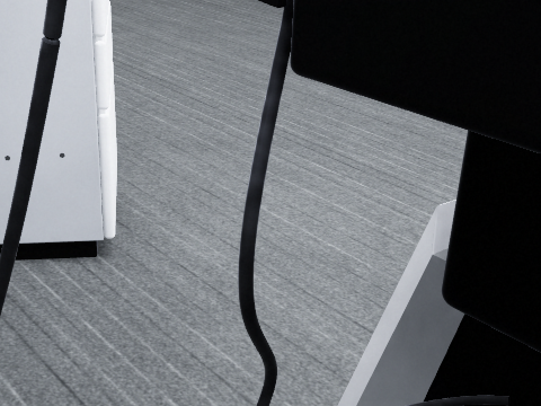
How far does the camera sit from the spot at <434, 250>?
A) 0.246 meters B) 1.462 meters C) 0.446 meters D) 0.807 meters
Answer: C
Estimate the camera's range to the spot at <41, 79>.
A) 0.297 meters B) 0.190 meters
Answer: B
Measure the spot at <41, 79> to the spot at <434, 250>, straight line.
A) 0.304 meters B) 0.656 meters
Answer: A
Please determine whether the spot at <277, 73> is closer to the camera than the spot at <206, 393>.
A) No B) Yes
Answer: B
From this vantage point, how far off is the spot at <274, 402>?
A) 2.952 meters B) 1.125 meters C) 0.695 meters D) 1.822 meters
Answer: B
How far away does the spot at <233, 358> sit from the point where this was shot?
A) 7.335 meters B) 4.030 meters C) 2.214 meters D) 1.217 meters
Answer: D
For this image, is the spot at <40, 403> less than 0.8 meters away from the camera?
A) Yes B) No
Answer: B
